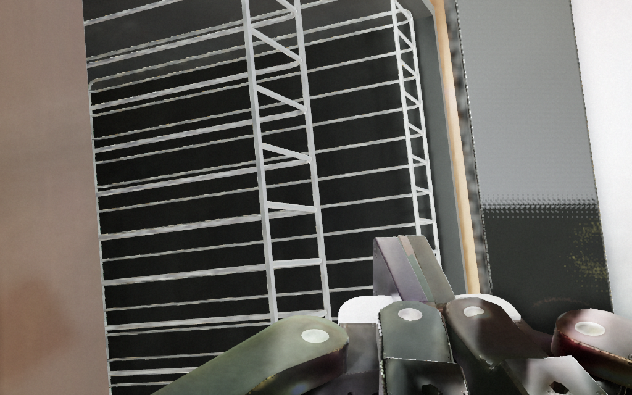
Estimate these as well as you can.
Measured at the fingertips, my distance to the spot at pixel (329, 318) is 322 mm.
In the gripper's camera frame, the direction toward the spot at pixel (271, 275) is down.
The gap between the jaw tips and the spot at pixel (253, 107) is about 265 mm.
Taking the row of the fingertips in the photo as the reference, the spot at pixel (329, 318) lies below it.
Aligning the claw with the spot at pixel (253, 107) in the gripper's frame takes 41 mm left and 14 mm down.
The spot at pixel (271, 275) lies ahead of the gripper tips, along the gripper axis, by 219 mm.
